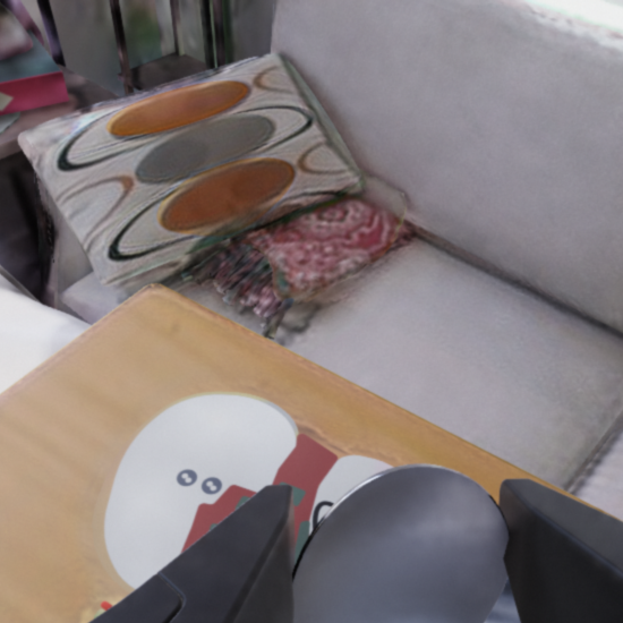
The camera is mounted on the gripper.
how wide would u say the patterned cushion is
10.7 inches
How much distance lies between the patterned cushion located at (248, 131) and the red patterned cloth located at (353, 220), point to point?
9.0 inches
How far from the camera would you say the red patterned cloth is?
47.9 inches
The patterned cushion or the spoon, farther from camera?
the patterned cushion
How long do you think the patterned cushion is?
18.9 inches
